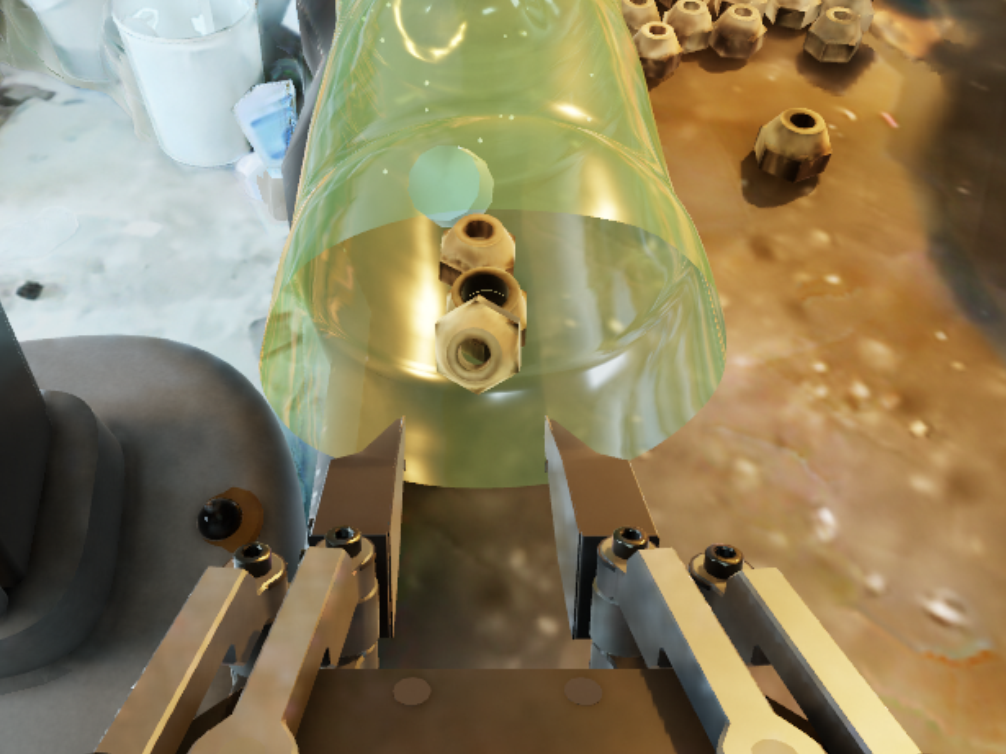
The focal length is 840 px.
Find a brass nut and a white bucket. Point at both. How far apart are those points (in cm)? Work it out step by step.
Brass nut: at (779, 148), depth ≈ 31.0 cm
White bucket: at (172, 66), depth ≈ 133.3 cm
Difference across the image ≈ 65.9 cm
Depth difference = 133.3 - 31.0 = 102.3 cm
Total distance = √(difference across the image² + depth difference²) = √(65.9² + 102.3²) = 121.7 cm
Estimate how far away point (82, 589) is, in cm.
68.5
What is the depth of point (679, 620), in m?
0.10
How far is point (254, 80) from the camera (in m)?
1.44
